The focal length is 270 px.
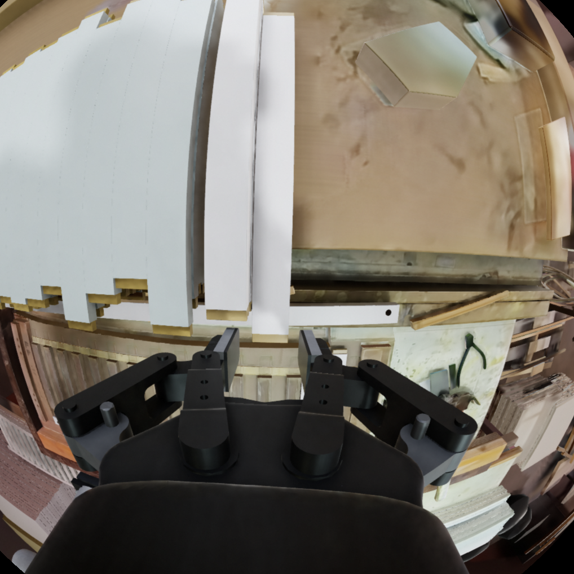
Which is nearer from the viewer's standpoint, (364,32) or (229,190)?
(229,190)

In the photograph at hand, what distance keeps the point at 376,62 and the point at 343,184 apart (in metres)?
0.104

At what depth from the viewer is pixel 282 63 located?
12.9cm

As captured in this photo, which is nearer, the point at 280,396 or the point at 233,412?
the point at 233,412

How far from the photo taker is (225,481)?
1.86 inches

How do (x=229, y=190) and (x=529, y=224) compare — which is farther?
(x=529, y=224)

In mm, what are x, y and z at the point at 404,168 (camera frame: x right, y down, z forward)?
(98, -97, 190)

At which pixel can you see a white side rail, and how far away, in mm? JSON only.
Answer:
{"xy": [307, 313], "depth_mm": 295}

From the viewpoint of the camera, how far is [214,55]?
0.133 metres

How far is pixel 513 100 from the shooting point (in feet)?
0.571

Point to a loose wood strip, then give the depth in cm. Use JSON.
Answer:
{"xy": [432, 319], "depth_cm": 32.0}

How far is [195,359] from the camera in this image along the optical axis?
0.104 metres

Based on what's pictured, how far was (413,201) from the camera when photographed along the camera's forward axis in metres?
0.195

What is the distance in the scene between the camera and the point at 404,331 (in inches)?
16.84

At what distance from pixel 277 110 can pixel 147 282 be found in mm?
128

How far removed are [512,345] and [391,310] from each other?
169.5 centimetres

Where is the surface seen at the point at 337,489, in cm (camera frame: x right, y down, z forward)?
(1.2, 4.5, 4.6)

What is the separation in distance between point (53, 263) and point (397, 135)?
28.0 cm

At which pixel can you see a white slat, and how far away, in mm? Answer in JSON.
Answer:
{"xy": [273, 99], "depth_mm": 134}

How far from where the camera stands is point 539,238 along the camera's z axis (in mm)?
207
